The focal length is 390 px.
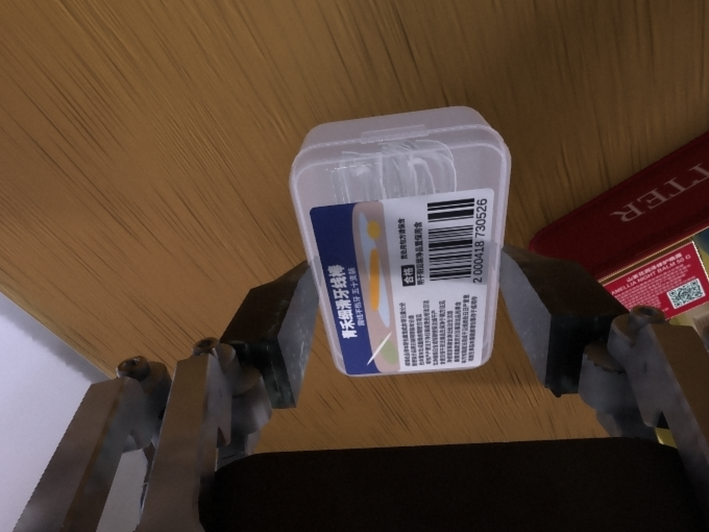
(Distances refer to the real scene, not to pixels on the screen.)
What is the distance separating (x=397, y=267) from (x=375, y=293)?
1.2 cm

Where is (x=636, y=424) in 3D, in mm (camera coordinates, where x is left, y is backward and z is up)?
(-51, -69, -29)

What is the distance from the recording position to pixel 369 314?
13.3 centimetres

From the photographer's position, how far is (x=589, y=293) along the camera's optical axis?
0.084 metres

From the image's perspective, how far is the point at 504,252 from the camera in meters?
0.113

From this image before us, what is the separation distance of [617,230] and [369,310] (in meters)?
0.139

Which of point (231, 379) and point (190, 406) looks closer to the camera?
point (190, 406)

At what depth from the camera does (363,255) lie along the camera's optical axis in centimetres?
11.9

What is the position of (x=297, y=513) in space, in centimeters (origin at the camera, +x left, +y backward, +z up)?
(0.7, -4.5, -2.9)

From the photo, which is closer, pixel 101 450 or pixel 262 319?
pixel 101 450

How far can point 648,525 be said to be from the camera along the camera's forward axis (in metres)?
0.039

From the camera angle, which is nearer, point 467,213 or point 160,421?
point 160,421

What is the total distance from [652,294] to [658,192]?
0.050 metres

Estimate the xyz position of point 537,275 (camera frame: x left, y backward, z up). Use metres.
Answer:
(-0.044, -0.093, -0.002)

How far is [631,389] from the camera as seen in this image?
6.9 centimetres

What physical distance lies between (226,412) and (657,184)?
0.724 ft

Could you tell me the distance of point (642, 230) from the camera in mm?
178

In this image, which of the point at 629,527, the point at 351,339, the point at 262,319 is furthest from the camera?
the point at 351,339

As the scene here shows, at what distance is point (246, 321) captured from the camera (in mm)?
91

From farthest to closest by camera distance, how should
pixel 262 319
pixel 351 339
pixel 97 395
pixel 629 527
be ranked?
pixel 351 339 > pixel 262 319 > pixel 97 395 > pixel 629 527

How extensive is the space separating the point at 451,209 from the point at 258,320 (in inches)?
2.37

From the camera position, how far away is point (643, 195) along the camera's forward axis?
0.626ft
